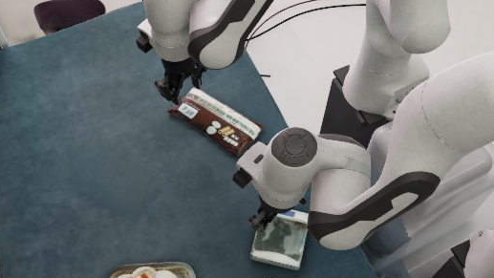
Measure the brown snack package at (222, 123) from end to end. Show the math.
Actual size: about 20.1 cm
Opposite edges: (183, 97), (251, 142)
Apparent size = sqrt((251 - 183)^2 + (142 - 97)^2) = 82 px
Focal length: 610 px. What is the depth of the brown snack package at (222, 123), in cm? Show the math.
Distance = focal length * actual size / apparent size = 610 * 20.1 / 82 = 149.5 cm
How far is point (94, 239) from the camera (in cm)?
131.6
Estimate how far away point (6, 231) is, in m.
1.328
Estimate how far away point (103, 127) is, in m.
1.454
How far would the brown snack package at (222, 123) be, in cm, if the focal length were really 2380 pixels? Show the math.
Distance = focal length * actual size / apparent size = 2380 * 20.1 / 82 = 583.4 cm
